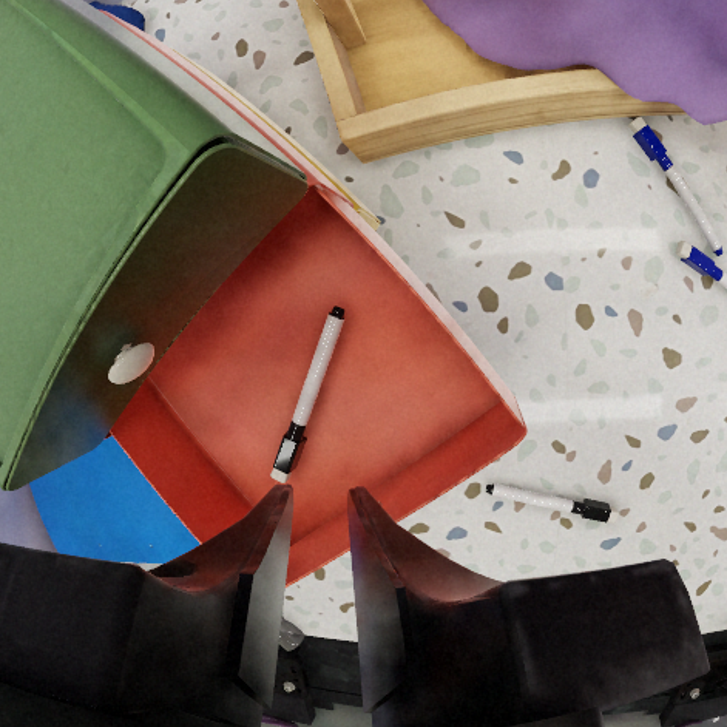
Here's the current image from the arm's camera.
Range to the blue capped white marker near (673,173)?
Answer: Maybe 24.0 centimeters.
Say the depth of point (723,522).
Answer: The depth is 27.7 centimeters.
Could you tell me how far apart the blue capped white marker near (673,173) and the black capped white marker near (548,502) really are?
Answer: 26.0 centimeters or so.
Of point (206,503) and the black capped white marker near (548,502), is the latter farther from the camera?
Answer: Yes
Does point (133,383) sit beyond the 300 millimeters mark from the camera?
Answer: No
